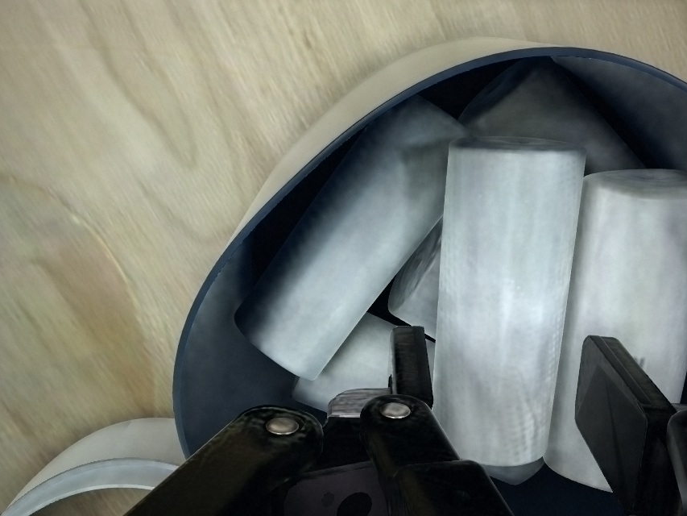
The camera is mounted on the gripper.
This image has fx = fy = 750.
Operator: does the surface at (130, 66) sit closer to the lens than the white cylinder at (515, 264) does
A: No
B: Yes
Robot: A: No
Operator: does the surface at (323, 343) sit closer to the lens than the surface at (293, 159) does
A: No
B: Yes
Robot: A: No
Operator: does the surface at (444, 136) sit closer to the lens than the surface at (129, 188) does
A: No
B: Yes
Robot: B: Yes
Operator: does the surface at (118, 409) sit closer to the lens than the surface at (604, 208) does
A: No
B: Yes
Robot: A: No
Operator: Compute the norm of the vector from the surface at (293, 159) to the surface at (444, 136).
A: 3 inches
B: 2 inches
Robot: B: 2 inches
